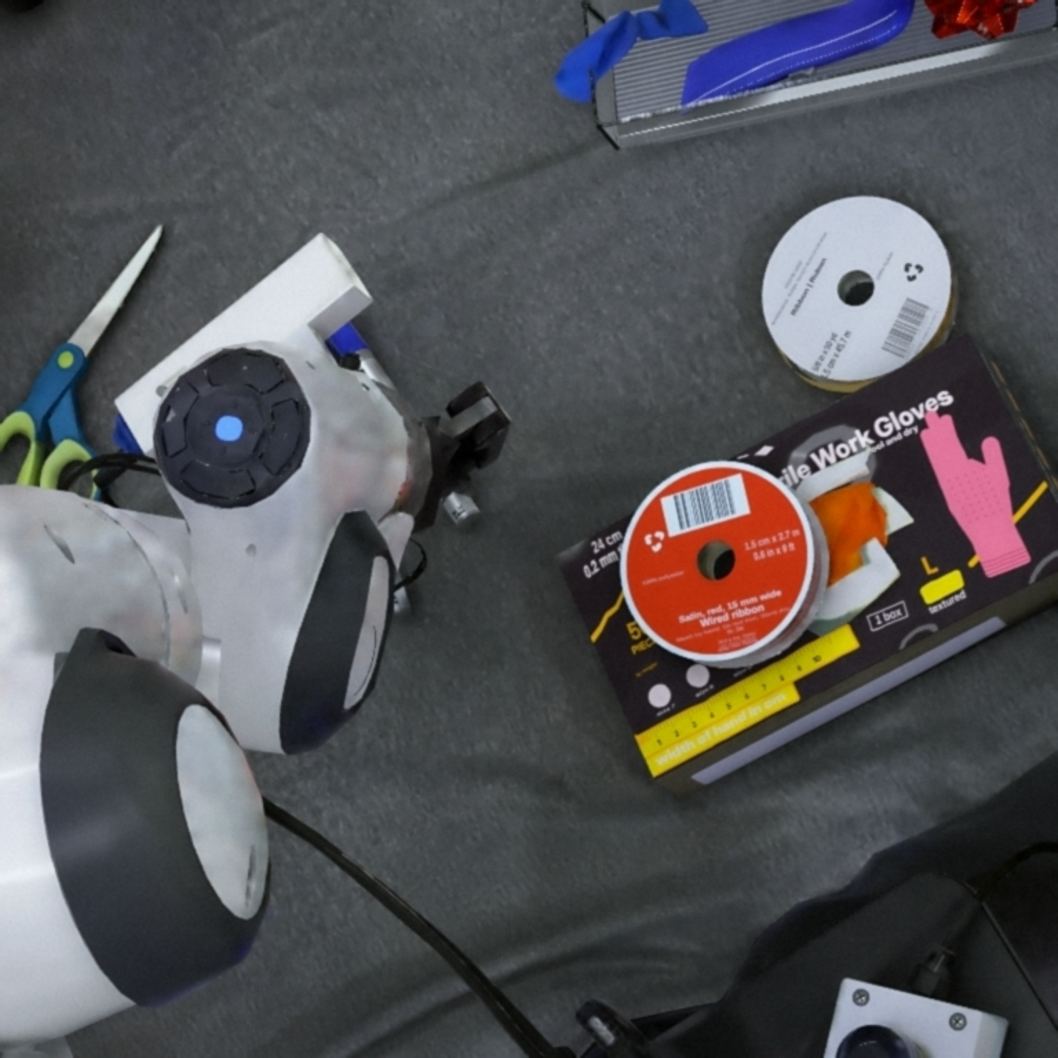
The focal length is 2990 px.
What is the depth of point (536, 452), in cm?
161.1
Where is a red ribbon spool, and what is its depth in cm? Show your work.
Pixel: (695, 526)
Edges: (632, 518), (818, 611)
Size in the image = √((818 - 632)² + (611 - 518)²) = 208 px
Real size ≈ 10.3 cm
Depth = focal length × real size / size in the image = 2990 × 10.3 / 208 = 148.1 cm
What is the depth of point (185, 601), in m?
1.09
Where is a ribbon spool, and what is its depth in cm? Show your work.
Pixel: (839, 338)
Edges: (771, 334), (943, 242)
Size in the image = √((943 - 771)² + (334 - 242)²) = 195 px
Real size ≈ 10.0 cm
Depth = focal length × real size / size in the image = 2990 × 10.0 / 195 = 153.3 cm
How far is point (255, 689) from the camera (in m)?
1.28
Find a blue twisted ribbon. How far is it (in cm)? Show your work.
Pixel: (613, 47)
Edges: (555, 86), (693, 5)
Size in the image = √((693 - 555)² + (86 - 5)²) = 160 px
Real size ≈ 8.9 cm
Depth = focal length × real size / size in the image = 2990 × 8.9 / 160 = 166.3 cm
